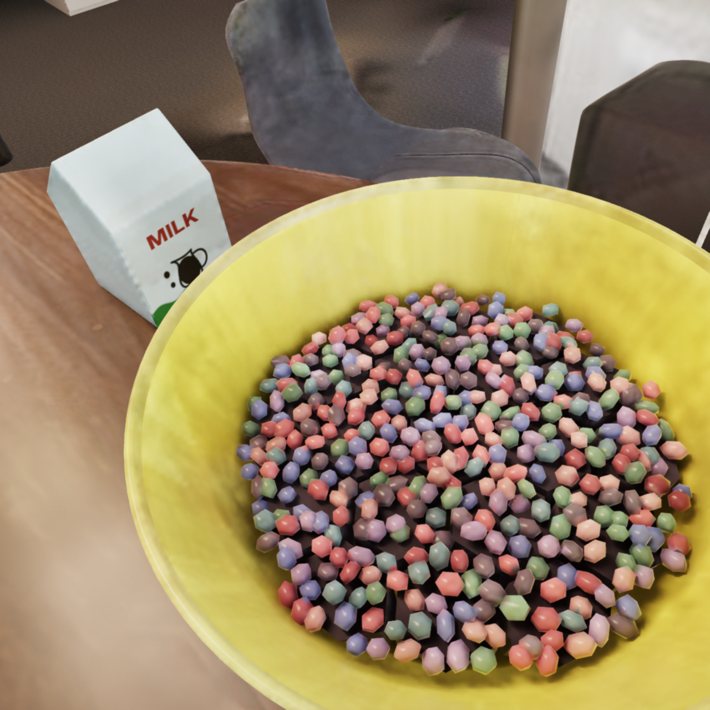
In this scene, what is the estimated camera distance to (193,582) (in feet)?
0.413

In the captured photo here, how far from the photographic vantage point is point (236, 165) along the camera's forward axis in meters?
0.353

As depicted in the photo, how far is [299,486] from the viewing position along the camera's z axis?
6.84 inches

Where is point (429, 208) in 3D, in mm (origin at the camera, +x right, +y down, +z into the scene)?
(27, -54, 211)

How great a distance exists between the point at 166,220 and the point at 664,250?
0.187 m

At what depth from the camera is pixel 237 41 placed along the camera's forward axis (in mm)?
1337

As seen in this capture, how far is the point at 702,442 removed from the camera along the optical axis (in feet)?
0.545

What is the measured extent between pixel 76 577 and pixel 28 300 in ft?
0.510

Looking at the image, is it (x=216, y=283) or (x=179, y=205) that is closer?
(x=216, y=283)

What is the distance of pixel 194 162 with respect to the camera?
24.3 cm

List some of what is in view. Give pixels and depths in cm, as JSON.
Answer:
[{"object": "white box", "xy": [111, 206], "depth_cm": 22.5}]

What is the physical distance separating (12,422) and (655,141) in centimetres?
106.8

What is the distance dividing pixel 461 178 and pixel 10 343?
216 mm

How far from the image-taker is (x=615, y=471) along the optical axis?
16.8cm

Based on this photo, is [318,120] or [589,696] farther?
[318,120]

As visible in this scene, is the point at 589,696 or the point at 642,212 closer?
the point at 589,696

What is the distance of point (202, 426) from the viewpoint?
173mm

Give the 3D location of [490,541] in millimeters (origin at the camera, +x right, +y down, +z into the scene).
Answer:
(36, 50, 153)
